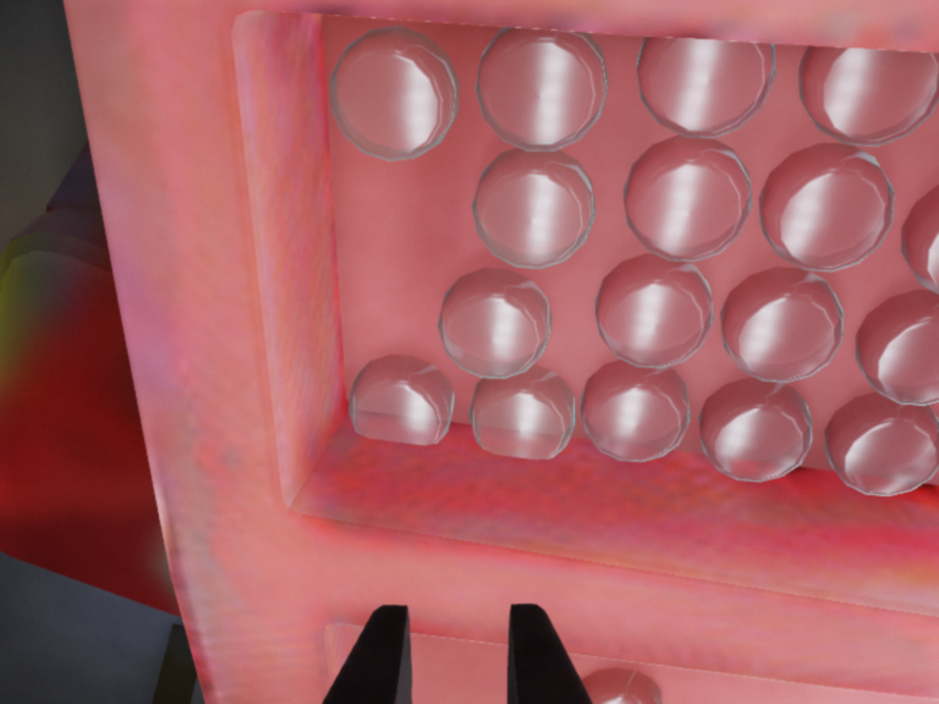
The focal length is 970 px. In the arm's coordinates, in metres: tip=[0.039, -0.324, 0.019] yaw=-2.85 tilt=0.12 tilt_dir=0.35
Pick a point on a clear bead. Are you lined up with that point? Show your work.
Clear bead: at (484, 342)
Spot straight below the gripper: (492, 434)
Offset right in the picture ≈ -0.001 m
Offset up in the picture ≈ 0.014 m
Picture right, in the arm's axes = (cos(yaw), sin(yaw)) = (cos(-2.85), sin(-2.85)) = (-0.958, -0.287)
Picture up, in the arm's axes = (-sin(yaw), cos(yaw)) = (0.287, -0.958)
Move = offset right × picture right + offset up × picture up = -0.001 × (-0.958, -0.287) + 0.014 × (0.287, -0.958) = (0.005, -0.013) m
Goal = tip + move = (0.039, -0.324) + (0.005, -0.013) = (0.044, -0.337) m
Distance to move = √(0.005² + (-0.013)²) = 0.014 m
Lined up (within 0.02 m)? 0.014 < 0.02, so yes
